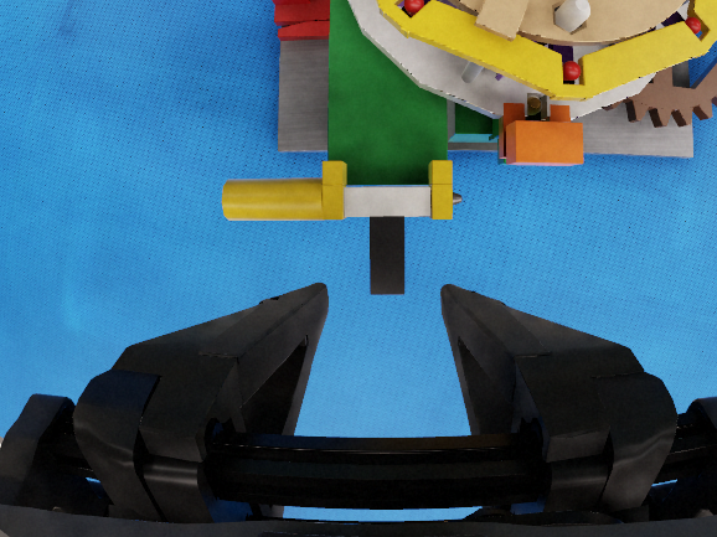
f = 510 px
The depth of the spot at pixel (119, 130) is 10.0 in.
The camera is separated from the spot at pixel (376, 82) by 7.0 in.
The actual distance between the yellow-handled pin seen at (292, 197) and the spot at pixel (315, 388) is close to 5.1 in.
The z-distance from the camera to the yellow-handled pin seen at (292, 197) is 6.7 in.
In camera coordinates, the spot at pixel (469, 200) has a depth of 9.7 in.
